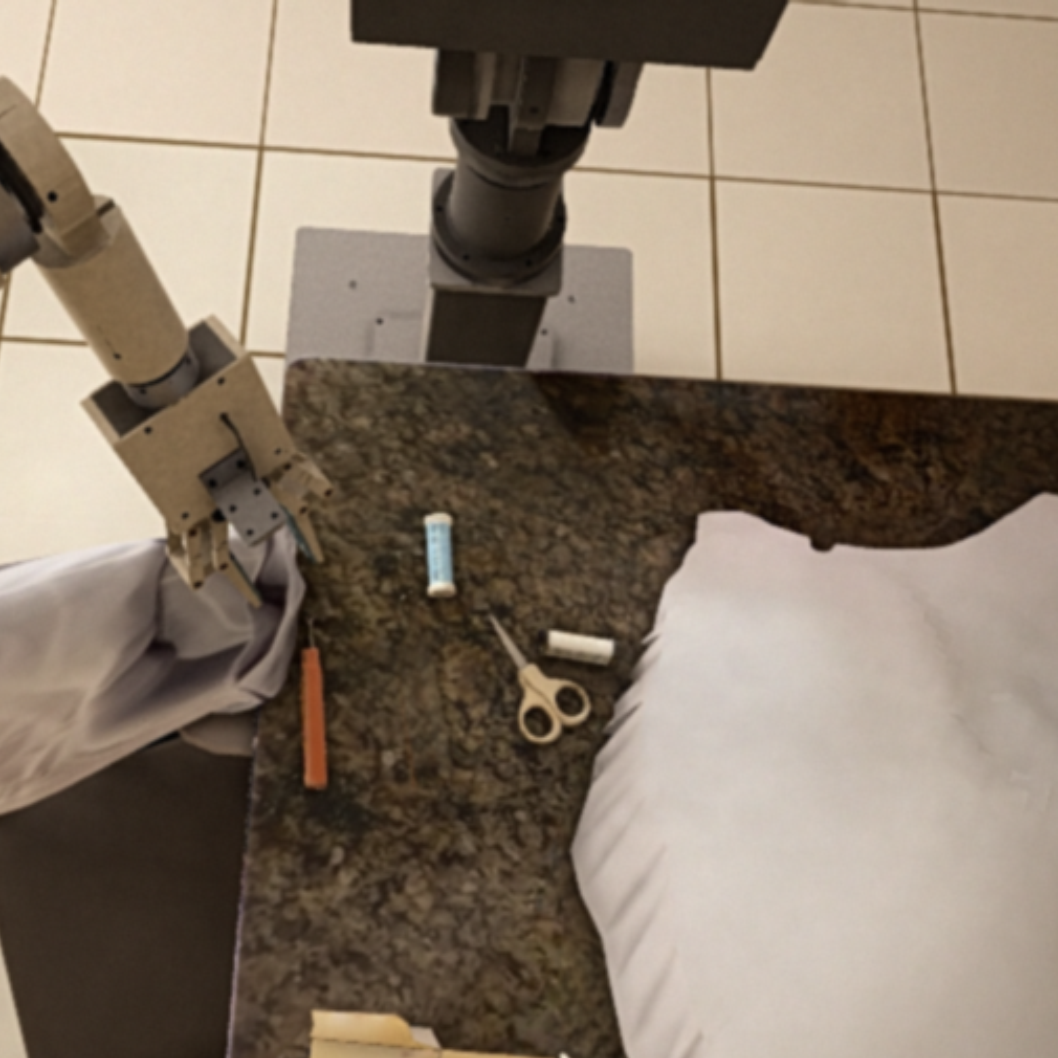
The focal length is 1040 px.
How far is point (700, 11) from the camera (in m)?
0.682
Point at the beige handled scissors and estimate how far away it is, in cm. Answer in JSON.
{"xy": [529, 673], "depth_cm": 77.3}
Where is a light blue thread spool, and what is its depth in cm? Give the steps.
Pixel: (441, 524)
Endpoints: (438, 513), (441, 596)
Apparent size = sqrt((441 - 438)^2 + (596 - 513)^2) = 83 px
Real size ≈ 6.3 cm
Distance from the camera = focal length * real size / apparent size = 1040 * 6.3 / 83 = 78.9 cm
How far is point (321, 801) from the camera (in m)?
0.751
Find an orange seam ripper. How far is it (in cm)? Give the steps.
Pixel: (313, 755)
Endpoints: (308, 622), (316, 787)
Apparent size = sqrt((316 - 308)^2 + (787 - 622)^2) = 165 px
Real size ≈ 12.2 cm
Distance from the camera = focal length * real size / apparent size = 1040 * 12.2 / 165 = 76.9 cm
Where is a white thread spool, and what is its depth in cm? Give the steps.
Pixel: (600, 654)
Endpoints: (536, 640), (617, 653)
Apparent size = sqrt((617 - 536)^2 + (653 - 640)^2) = 82 px
Real size ≈ 6.1 cm
Distance from the camera = focal length * real size / apparent size = 1040 * 6.1 / 82 = 77.4 cm
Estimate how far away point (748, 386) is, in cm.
85.0
